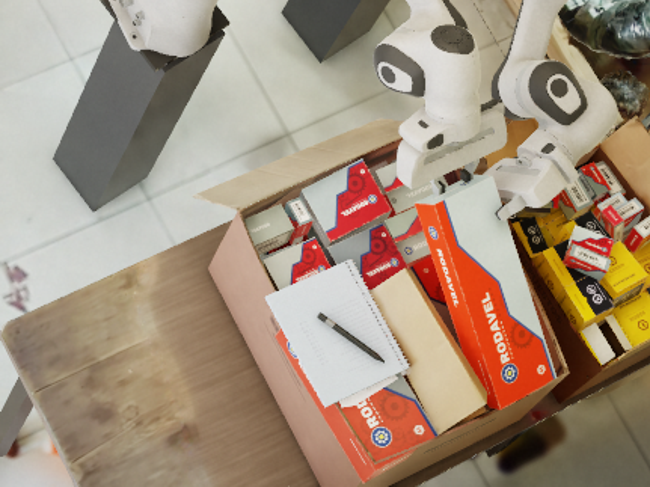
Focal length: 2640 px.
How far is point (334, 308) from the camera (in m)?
4.324
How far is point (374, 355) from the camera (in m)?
4.302
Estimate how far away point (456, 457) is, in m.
4.615
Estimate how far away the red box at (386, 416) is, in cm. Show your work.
Real span ≈ 10.5 cm
Endpoints: (372, 393), (406, 449)
Apparent span = √((406 - 372)² + (449 - 393)²) = 66 px
Distance = focal length × real span / apparent span = 2640 × 10.5 / 66 = 420.0 cm
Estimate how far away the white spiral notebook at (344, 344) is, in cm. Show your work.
Real span ≈ 22.0 cm
Endpoints: (308, 277), (372, 395)
Apparent span = √((372 - 308)² + (395 - 277)²) = 134 px
Distance = focal length × real span / apparent span = 2640 × 22.0 / 134 = 433.4 cm
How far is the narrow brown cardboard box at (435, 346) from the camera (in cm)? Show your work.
Real span ≈ 8.5 cm
Endpoints: (408, 363), (452, 336)
Apparent span = √((452 - 408)² + (363 - 336)²) = 52 px
Distance = focal length × real span / apparent span = 2640 × 8.5 / 52 = 431.5 cm
